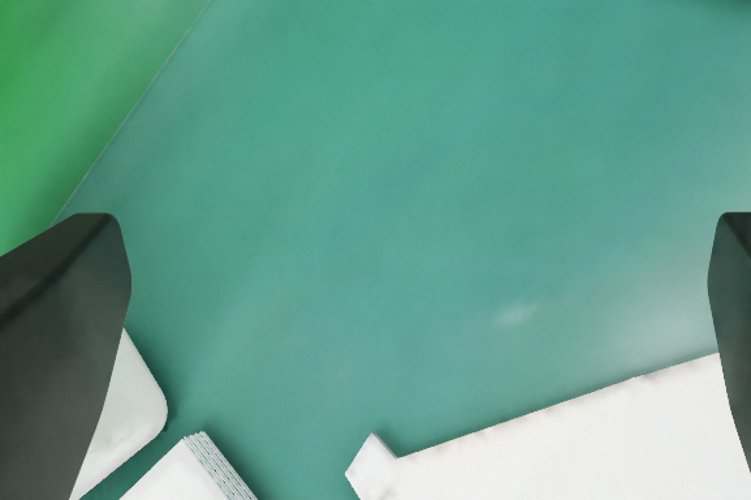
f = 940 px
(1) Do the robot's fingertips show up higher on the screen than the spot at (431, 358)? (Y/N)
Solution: Y.
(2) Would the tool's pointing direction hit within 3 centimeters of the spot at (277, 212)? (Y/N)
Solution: N.
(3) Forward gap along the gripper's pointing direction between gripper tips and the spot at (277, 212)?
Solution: 10.2 centimeters.
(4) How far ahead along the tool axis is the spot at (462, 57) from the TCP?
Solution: 11.0 centimeters.
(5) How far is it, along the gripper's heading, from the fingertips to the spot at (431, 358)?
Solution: 7.3 centimeters.
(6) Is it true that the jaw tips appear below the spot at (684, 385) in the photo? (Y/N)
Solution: N.
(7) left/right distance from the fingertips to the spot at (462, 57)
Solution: Right by 0.5 centimeters.
